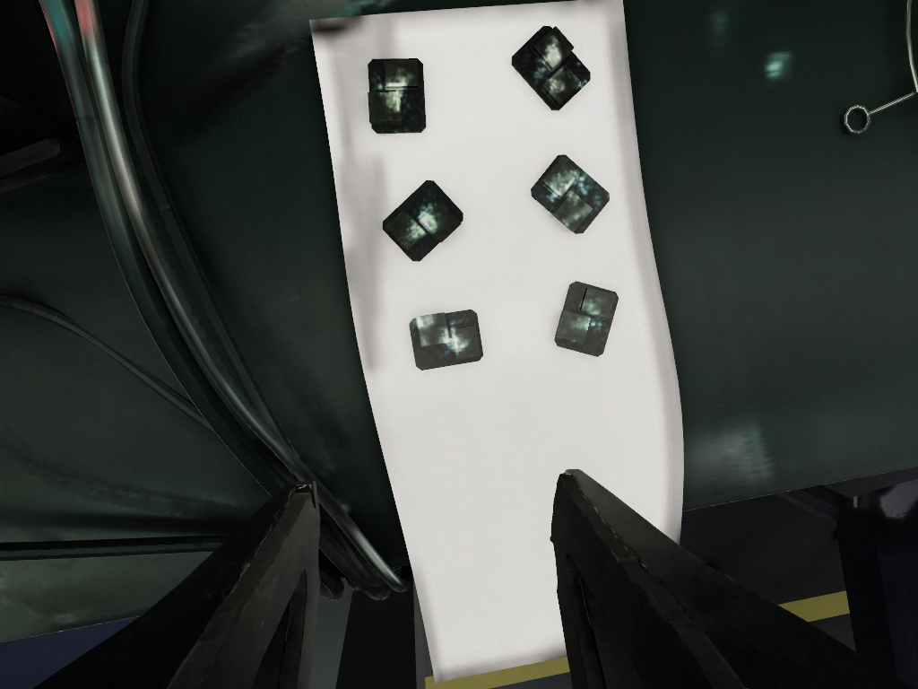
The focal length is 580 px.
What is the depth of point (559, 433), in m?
0.177
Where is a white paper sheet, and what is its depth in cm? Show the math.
Position in the image: (490, 479)
Edge pixels: (465, 8), (560, 657)
Size in pixels = √((560 − 465)² + (657 − 8)²) = 656 px
Actual size ≈ 19.9 cm
Distance = focal length × actual size ÷ size in pixels = 580 × 19.9 ÷ 656 = 17.6 cm
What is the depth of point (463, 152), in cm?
16.8
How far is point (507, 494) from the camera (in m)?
0.177
